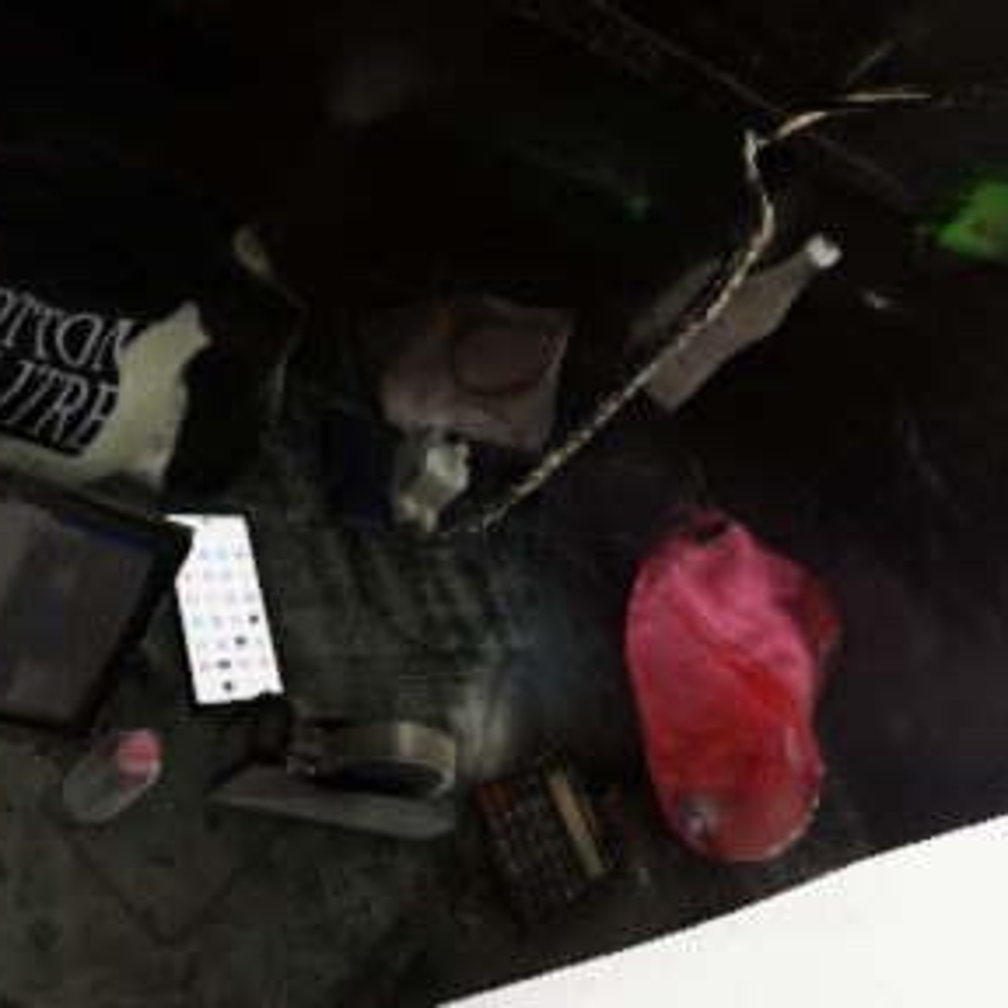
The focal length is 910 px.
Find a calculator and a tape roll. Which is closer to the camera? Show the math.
Calculator: at (526, 834), depth ≈ 79.9 cm
Tape roll: at (372, 740), depth ≈ 64.5 cm
Compare the depths: 64.5 < 79.9
Closer: tape roll
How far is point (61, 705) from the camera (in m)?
0.61
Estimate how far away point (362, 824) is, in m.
0.72
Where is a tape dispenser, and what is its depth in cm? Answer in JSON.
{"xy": [278, 729], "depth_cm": 63.3}
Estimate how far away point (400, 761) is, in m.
0.65
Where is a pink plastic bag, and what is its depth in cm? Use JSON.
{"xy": [705, 652], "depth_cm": 98.1}
